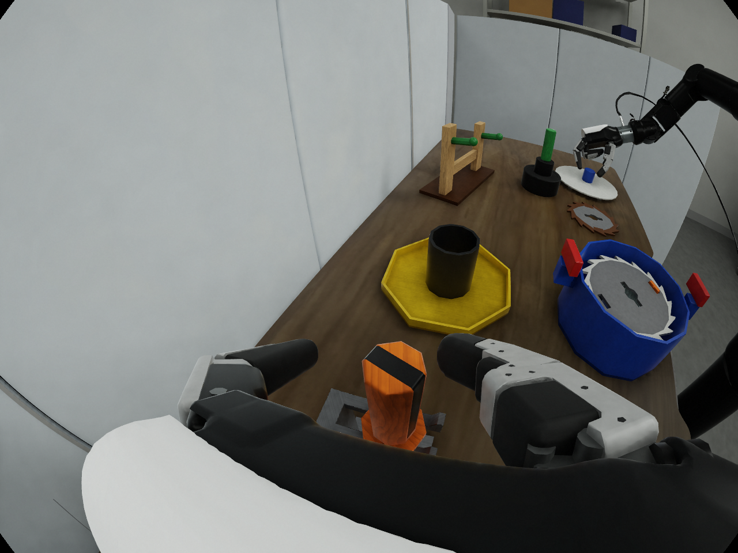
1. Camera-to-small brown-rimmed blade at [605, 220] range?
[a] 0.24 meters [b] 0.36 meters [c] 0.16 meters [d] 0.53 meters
d
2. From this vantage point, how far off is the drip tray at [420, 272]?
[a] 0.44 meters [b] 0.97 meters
a
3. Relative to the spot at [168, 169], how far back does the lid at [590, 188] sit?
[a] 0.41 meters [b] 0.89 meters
a
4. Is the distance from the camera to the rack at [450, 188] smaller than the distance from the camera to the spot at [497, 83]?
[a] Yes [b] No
a
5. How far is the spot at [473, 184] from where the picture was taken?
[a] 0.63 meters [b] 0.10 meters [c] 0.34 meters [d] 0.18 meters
a
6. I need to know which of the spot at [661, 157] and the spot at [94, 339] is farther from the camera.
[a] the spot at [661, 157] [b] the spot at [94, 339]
a
